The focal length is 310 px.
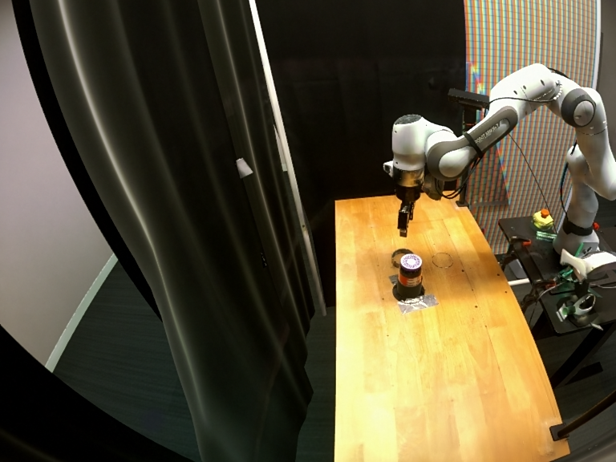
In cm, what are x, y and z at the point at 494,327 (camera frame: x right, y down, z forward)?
(55.3, 28.6, 76.4)

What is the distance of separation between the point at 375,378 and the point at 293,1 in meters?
1.375

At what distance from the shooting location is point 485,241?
105.0 cm

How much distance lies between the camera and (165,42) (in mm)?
438

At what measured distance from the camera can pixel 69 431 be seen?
0.304 m

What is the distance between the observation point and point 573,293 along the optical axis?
2.550 ft

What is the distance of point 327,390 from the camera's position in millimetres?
1540

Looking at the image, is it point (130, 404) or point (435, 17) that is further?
point (130, 404)

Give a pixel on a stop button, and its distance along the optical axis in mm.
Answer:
[537, 222], 1025 mm

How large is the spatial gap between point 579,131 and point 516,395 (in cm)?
74.5

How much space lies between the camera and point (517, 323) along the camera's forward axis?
29.56 inches

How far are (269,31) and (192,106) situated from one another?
0.841 metres

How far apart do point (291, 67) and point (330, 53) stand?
0.605 feet

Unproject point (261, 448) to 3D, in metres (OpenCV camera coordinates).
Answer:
(-0.160, 0.743, 0.858)

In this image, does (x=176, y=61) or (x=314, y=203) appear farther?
(x=314, y=203)

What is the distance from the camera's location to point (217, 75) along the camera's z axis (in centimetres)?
77.8

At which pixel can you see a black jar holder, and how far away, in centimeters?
[401,295], 92.2 centimeters

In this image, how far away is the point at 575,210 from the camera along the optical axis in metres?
0.765

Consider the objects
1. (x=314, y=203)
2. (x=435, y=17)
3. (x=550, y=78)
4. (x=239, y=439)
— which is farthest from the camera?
(x=314, y=203)
